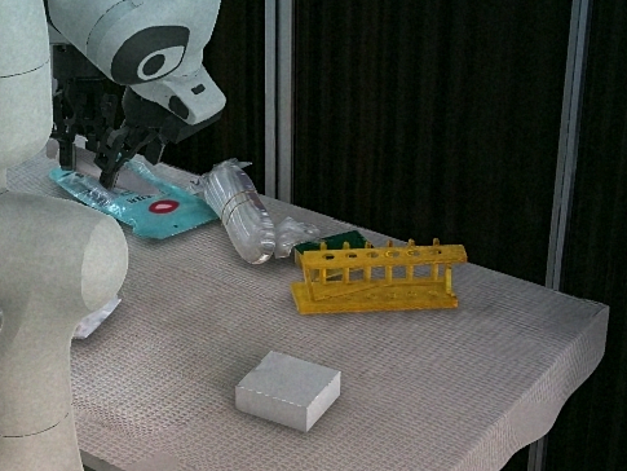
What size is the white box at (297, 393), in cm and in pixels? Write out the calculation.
Real size ≈ 10.7 cm
Opposite edges: (245, 376), (330, 404)
Apparent size = √((330 − 245)² + (404 − 376)²) = 89 px
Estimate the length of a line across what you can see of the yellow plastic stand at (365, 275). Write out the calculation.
Real size ≈ 19.3 cm
Opposite edges: (305, 278), (451, 272)
Apparent size = √((451 − 305)² + (278 − 272)²) = 146 px
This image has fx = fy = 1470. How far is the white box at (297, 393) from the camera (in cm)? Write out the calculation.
Depth = focal length × real size ÷ apparent size = 1470 × 10.7 ÷ 89 = 176.7 cm
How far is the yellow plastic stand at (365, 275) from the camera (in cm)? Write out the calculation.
Depth = focal length × real size ÷ apparent size = 1470 × 19.3 ÷ 146 = 194.3 cm
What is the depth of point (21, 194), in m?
1.429
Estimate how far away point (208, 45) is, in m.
2.334
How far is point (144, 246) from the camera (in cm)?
214.1
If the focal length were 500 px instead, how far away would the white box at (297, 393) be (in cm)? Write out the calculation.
Depth = focal length × real size ÷ apparent size = 500 × 10.7 ÷ 89 = 60.1 cm
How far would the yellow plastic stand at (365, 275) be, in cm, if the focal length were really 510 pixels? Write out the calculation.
Depth = focal length × real size ÷ apparent size = 510 × 19.3 ÷ 146 = 67.4 cm
